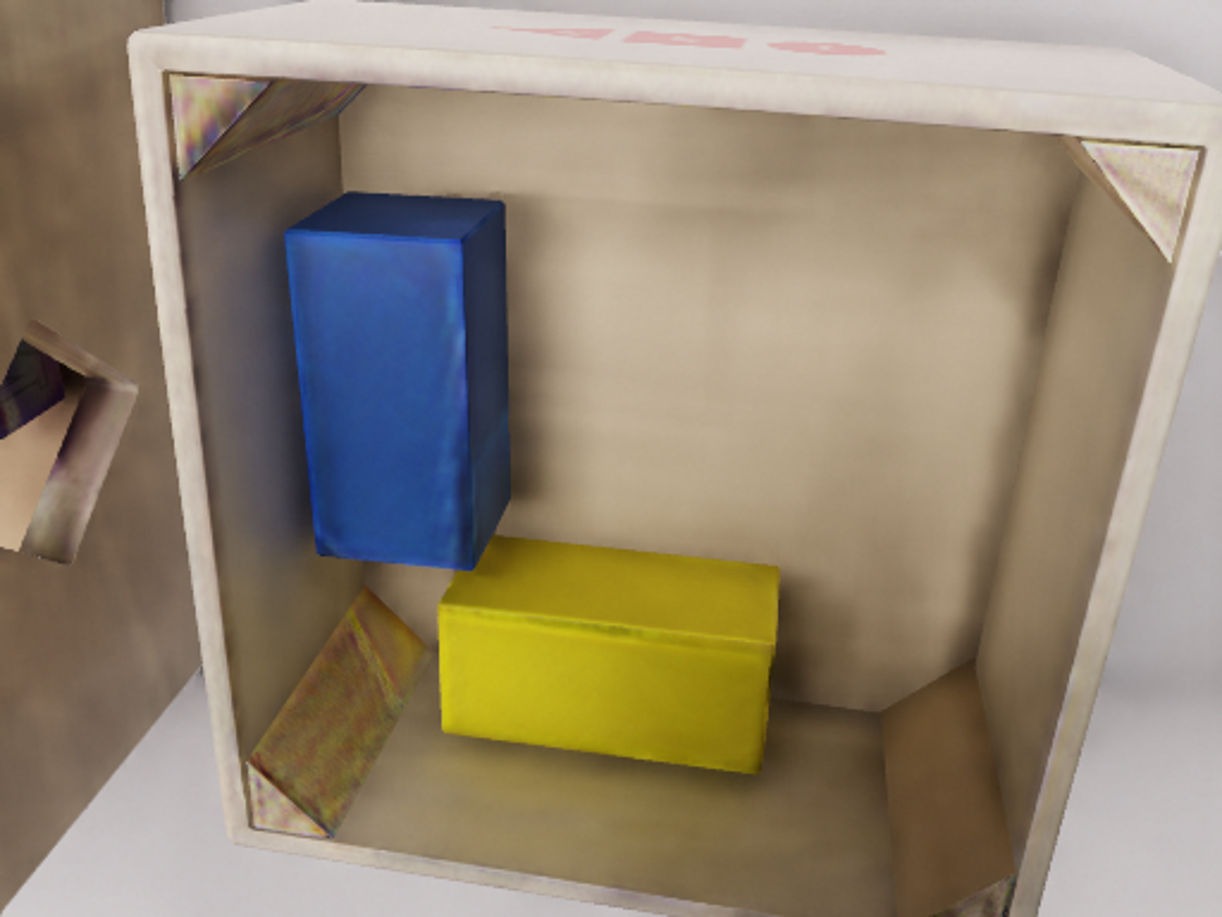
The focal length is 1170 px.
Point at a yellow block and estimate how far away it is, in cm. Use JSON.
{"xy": [585, 643], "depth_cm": 20.5}
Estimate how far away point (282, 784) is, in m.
0.194
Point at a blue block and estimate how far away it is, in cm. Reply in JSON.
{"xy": [361, 285], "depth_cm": 18.2}
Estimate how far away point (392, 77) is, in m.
0.140
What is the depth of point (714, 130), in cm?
19.1
